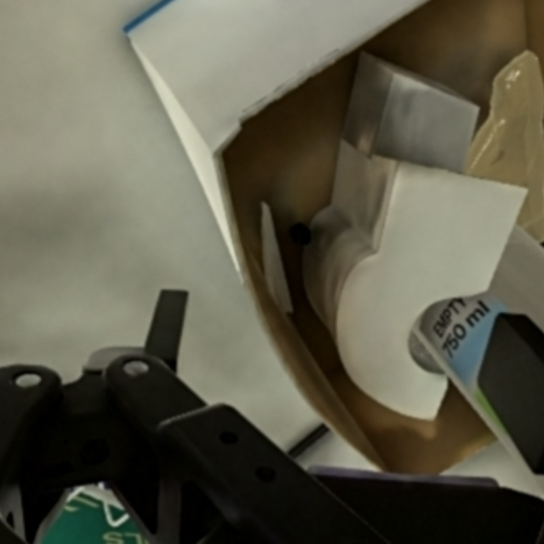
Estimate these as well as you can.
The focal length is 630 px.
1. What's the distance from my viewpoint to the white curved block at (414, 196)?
Around 298 mm.
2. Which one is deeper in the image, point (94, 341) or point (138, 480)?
Point (94, 341).
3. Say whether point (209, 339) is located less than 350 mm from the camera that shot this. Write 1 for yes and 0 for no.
0
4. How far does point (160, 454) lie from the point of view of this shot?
Around 96 mm.
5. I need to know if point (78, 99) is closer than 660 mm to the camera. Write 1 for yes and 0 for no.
1
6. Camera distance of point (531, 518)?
Around 92 mm.
